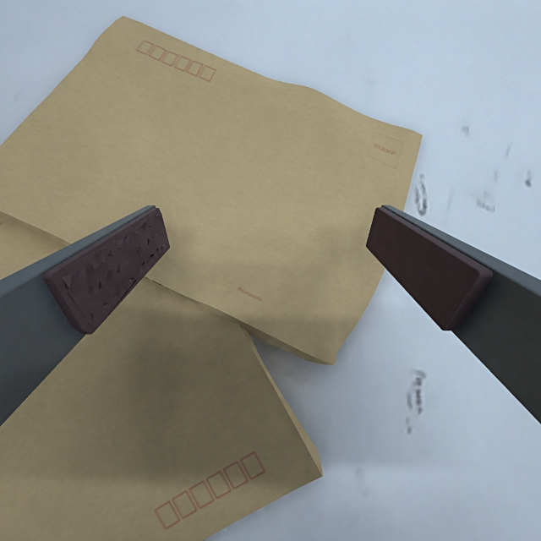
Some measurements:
In order to align with the point at [158, 64], should the arm translate left or right?
Left
By how much, and which way, is the point at [134, 37] off to the side of the gripper (inches)?
3.7 inches left
What's the along-axis gap between the gripper tips and the point at [19, 234] (inches)?
1.2 inches
